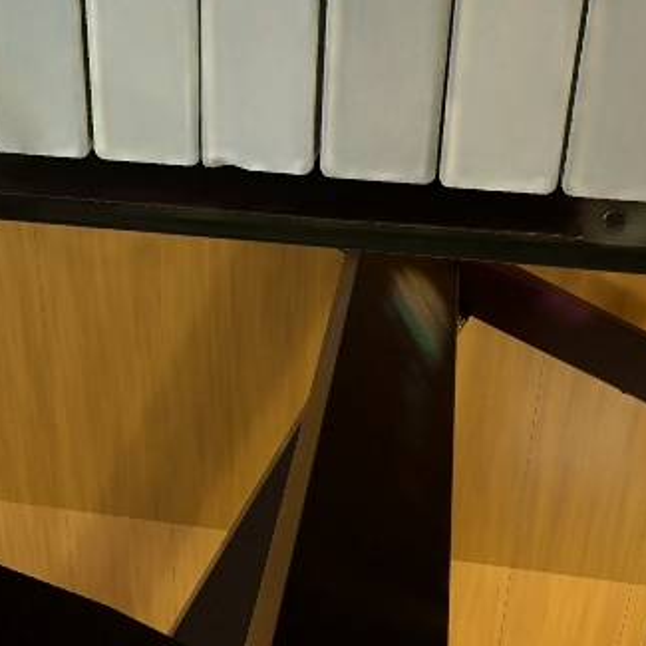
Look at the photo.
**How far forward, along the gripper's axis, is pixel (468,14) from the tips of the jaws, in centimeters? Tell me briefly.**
8.3 centimeters from the fingertips.

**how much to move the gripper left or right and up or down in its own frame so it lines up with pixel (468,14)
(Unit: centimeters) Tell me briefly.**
You'd move 3.2 centimeters right and 4.2 centimeters up.

